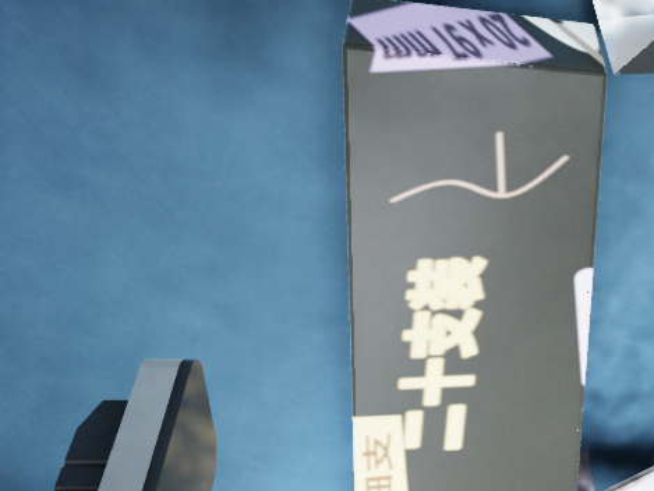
**On which side, left or right, of the fingers is the point at (x=347, y=177)?**
left

**After a 6.3 centimeters push forward along its pointing axis, is the end effector still shy of the small black box at pixel (x=420, y=98)?**
no

**Should the end effector go left or right so it's aligned with the small black box at pixel (x=420, y=98)?**
left

**aligned with the point at (x=402, y=115) within 4 centimeters?**
yes

**Need the left-right offset of the point at (x=108, y=108) wrt the fingertips. Use cm.**
left: 6.9 centimeters

